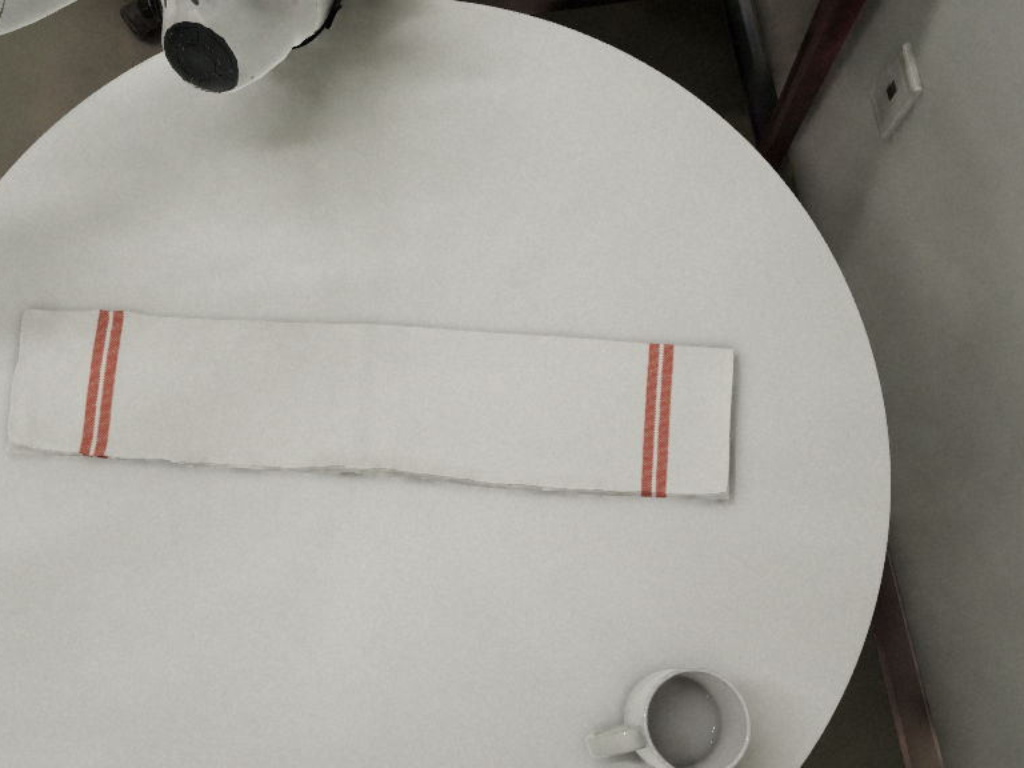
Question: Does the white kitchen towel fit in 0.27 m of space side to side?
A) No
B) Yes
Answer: B

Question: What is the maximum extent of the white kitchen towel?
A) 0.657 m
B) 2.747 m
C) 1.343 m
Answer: A

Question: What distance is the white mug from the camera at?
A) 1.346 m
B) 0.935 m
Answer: B

